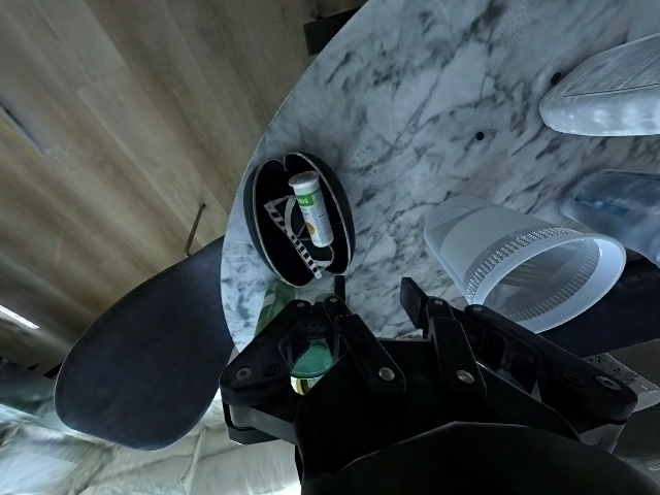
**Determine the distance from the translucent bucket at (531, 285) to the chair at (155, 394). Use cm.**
81.8 cm

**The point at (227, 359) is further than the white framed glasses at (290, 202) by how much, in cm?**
52.2 cm

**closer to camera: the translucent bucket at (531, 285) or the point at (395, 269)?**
The translucent bucket at (531, 285)

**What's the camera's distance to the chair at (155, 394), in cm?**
54.4 cm

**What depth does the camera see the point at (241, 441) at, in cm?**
7.3 cm

